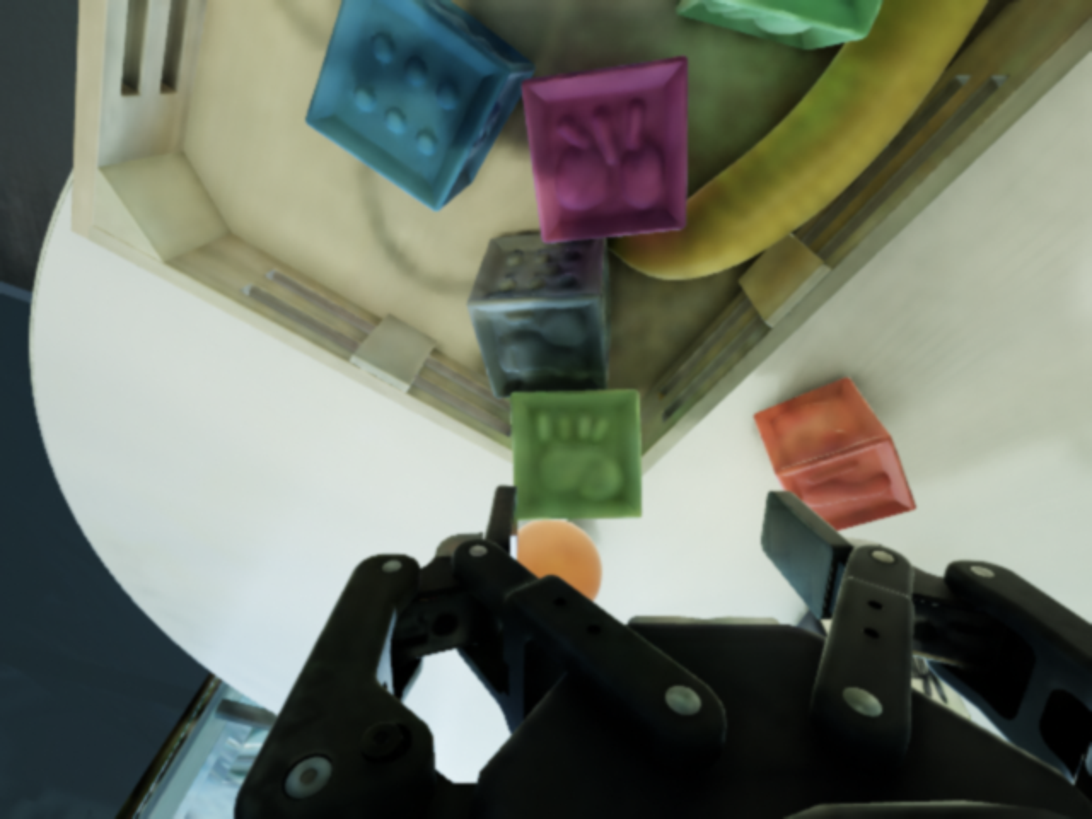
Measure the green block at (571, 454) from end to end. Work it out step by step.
Real span ≈ 5.3 cm
Opposite edges: (512, 456), (641, 453)
Span in pixels = √((641 − 512)² + (456 − 453)²) = 129 px
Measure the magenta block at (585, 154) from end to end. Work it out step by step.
Real span ≈ 5.4 cm
Opposite edges: (530, 162), (687, 141)
Span in pixels = √((687 − 530)² + (162 − 141)²) = 158 px
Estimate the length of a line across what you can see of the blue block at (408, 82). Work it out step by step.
Real span ≈ 7.3 cm
Opposite edges: (333, 32), (494, 140)
Span in pixels = √((494 − 333)² + (140 − 32)²) = 194 px
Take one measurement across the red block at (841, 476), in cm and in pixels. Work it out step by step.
Real span ≈ 7.6 cm
Opposite edges: (808, 392), (860, 525)
Span in pixels = √((860 − 808)² + (525 − 392)²) = 143 px
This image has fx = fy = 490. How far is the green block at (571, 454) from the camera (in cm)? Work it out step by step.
Distance = focal length × real span ÷ span in pixels = 490 × 5.3 ÷ 129 = 20.1 cm
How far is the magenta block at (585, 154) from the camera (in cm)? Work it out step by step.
Distance = focal length × real span ÷ span in pixels = 490 × 5.4 ÷ 158 = 16.7 cm
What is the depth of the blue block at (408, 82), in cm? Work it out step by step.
Distance = focal length × real span ÷ span in pixels = 490 × 7.3 ÷ 194 = 18.4 cm
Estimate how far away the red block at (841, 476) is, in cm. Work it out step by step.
Distance = focal length × real span ÷ span in pixels = 490 × 7.6 ÷ 143 = 26.0 cm
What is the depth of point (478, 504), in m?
0.36
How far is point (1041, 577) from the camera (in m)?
0.35
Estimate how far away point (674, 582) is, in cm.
39.1
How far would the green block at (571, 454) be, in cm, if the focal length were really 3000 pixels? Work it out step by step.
Distance = focal length × real span ÷ span in pixels = 3000 × 5.3 ÷ 129 = 123.3 cm
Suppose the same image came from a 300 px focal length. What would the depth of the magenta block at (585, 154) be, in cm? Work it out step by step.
Distance = focal length × real span ÷ span in pixels = 300 × 5.4 ÷ 158 = 10.3 cm
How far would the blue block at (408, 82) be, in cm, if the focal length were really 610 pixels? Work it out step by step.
Distance = focal length × real span ÷ span in pixels = 610 × 7.3 ÷ 194 = 23.0 cm
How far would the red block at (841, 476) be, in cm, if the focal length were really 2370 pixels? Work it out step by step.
Distance = focal length × real span ÷ span in pixels = 2370 × 7.6 ÷ 143 = 126.0 cm
